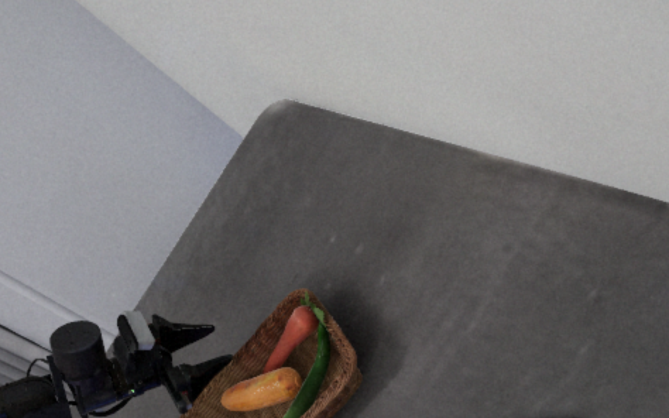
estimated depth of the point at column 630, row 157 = 1.12 meters.
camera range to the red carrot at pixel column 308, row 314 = 1.38 meters.
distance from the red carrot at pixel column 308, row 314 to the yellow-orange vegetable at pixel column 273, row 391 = 0.11 meters.
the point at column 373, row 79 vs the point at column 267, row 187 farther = The point at column 267, row 187.
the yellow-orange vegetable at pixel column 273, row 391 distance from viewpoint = 1.37 meters.
